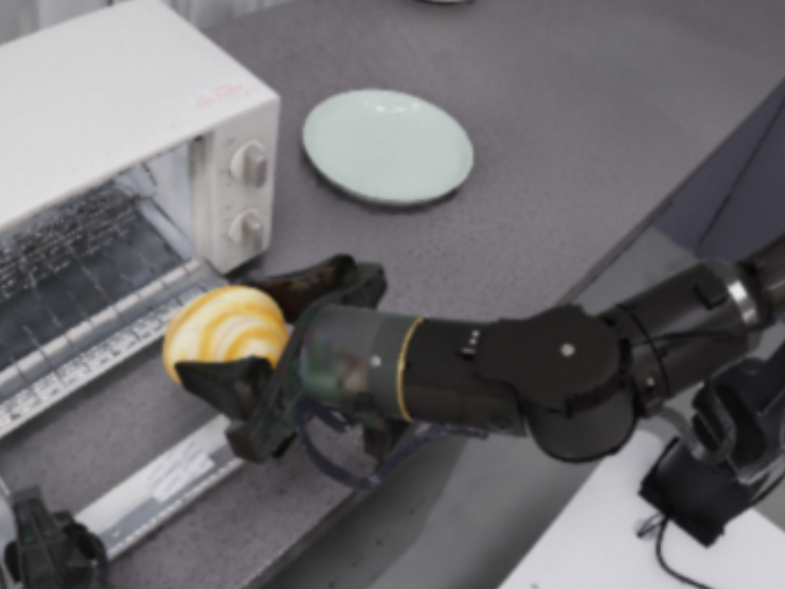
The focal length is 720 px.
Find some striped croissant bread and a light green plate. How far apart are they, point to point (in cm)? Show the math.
Striped croissant bread: pixel (222, 329), depth ≈ 39.4 cm
Light green plate: pixel (415, 148), depth ≈ 83.9 cm
Offset in the image plane ≈ 17.2 cm
Depth offset = 83.9 − 39.4 = 44.5 cm
Straight-line distance = √(offset in the image plane² + depth offset²) = √(17.2² + 44.5²) = 47.7 cm
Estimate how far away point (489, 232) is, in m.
0.774
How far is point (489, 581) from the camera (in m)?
1.311
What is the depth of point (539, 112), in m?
0.963
